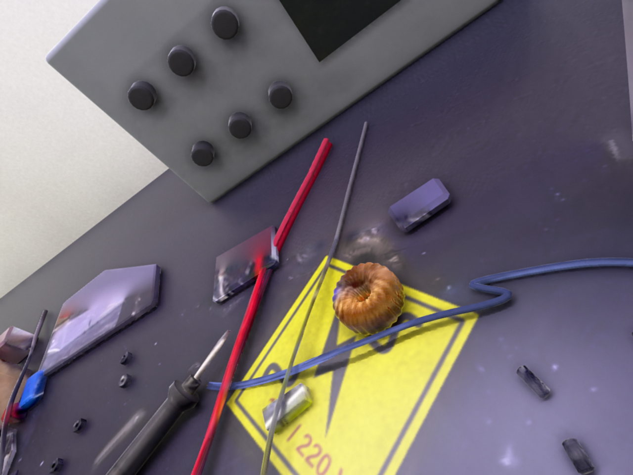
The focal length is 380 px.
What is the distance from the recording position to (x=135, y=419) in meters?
0.232

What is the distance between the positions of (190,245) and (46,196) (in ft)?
1.041

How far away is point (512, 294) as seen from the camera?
0.145 meters

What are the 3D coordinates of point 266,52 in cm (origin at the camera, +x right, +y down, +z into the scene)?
(-3.6, -13.4, 27.5)

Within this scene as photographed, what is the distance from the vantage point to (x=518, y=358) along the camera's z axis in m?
0.131

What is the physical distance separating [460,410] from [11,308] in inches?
25.07

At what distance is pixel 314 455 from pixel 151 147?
0.262 metres

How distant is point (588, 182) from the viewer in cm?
15.4

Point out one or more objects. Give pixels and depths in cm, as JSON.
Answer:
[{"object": "copper choke", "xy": [367, 304], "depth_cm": 16.0}, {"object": "red audio cable", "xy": [235, 355], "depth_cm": 20.4}, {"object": "thin cable", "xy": [308, 312], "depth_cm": 18.9}]

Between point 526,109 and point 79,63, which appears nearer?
point 526,109

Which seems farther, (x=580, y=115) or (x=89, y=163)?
(x=89, y=163)

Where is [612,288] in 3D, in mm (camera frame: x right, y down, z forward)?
(99, 17, 127)

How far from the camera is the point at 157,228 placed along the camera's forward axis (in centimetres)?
39.9

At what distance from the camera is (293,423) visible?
0.547 ft

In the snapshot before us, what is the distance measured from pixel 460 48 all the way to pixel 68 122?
1.434ft

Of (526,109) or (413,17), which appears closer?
(526,109)

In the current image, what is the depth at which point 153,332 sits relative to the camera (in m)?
0.280

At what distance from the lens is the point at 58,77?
1.371 feet
